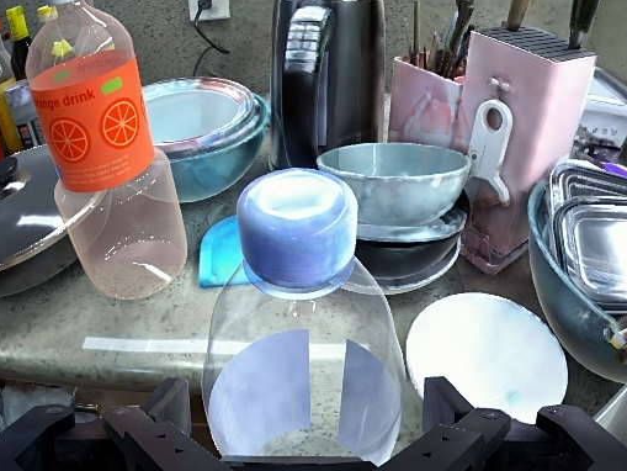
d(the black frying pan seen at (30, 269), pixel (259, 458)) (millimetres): 429
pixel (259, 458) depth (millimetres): 90
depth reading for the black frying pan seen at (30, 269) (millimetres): 408
